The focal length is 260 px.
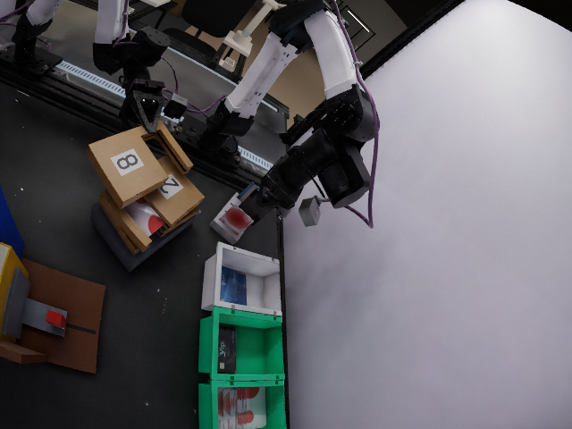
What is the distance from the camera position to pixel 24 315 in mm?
210

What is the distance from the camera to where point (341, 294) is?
52.4 cm

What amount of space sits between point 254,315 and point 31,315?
1.230 ft

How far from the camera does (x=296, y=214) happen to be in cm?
77.1

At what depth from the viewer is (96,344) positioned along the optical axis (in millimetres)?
278

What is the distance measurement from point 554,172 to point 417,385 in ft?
1.339

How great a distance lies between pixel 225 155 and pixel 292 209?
0.267 meters

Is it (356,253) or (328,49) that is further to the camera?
(356,253)

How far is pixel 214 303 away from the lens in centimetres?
38.7

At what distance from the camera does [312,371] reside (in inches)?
19.49

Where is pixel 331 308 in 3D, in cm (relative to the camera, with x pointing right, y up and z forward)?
(9.9, -20.7, 53.1)

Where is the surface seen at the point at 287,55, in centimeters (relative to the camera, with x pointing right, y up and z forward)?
(0.3, 32.0, 45.1)

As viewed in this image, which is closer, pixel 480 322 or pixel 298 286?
pixel 480 322

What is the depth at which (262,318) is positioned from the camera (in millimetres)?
431

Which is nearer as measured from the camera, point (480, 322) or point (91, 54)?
point (480, 322)

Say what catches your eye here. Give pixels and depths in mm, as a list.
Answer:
- book rack (52, 303): 257 mm
- card stand (218, 224): 543 mm
- red patterned card (235, 222): 540 mm
- tan box (126, 152): 342 mm

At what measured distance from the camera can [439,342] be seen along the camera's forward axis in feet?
1.055

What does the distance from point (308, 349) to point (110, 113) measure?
2.438 ft
